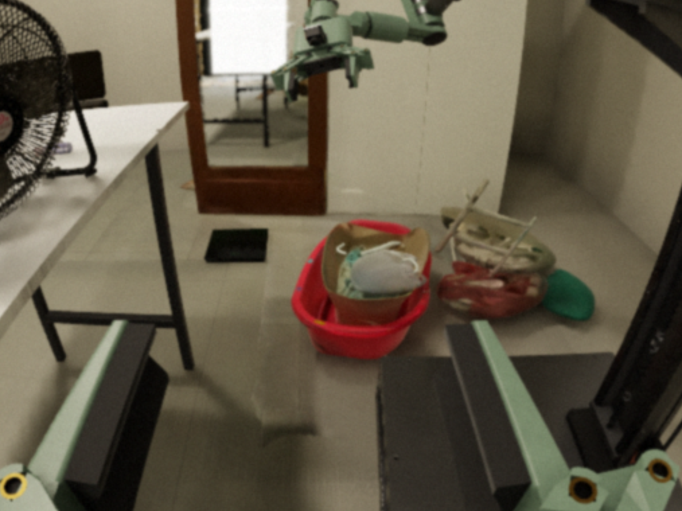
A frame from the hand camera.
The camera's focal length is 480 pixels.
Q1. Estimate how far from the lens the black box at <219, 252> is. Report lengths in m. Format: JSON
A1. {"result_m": 2.00}

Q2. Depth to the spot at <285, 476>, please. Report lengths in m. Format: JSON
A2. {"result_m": 1.12}

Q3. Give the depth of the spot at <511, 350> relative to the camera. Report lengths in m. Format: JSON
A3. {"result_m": 1.56}

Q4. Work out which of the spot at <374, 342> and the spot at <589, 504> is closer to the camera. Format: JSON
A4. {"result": "spot at <589, 504>"}

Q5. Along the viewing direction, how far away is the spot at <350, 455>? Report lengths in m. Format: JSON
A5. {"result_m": 1.19}

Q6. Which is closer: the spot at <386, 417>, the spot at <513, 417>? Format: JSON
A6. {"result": "spot at <513, 417>"}

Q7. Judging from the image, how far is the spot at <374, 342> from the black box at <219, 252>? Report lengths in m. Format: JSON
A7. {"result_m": 0.89}

